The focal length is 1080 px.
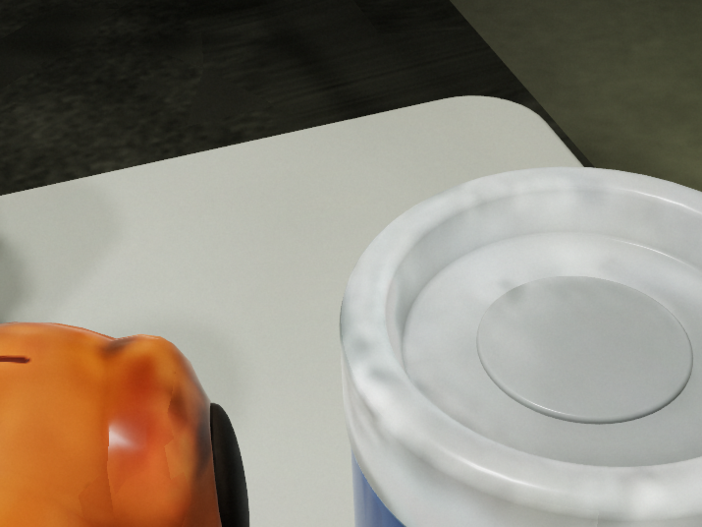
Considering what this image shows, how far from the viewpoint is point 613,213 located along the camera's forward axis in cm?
26.8

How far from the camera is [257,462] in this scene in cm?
47.5

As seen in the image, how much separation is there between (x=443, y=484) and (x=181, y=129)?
2.125 metres

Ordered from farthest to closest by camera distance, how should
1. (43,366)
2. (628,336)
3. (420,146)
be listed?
(420,146) → (628,336) → (43,366)

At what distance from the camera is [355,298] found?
238 mm

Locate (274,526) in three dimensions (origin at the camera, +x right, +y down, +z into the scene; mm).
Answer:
(-32, 111, 449)

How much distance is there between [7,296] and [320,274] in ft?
0.553

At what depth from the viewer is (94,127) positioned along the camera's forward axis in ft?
7.527

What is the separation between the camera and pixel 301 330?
53.9 cm

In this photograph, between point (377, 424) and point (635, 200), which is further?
point (635, 200)

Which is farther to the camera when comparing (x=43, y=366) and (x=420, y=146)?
(x=420, y=146)

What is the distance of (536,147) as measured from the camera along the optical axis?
0.652 m

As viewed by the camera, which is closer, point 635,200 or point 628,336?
point 628,336

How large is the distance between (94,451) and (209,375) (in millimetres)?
358

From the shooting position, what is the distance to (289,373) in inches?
20.36

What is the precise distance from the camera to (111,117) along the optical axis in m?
2.321

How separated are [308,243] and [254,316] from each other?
0.207 feet

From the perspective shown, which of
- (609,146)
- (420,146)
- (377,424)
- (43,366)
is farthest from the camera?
(609,146)

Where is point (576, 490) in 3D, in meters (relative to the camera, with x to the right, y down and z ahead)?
(0.041, 0.041, 0.197)

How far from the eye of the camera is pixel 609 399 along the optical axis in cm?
22.8

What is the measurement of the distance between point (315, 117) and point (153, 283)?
174.1 cm

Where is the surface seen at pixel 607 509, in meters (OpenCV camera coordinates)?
(0.046, 0.044, 0.195)

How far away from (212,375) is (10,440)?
0.362 metres
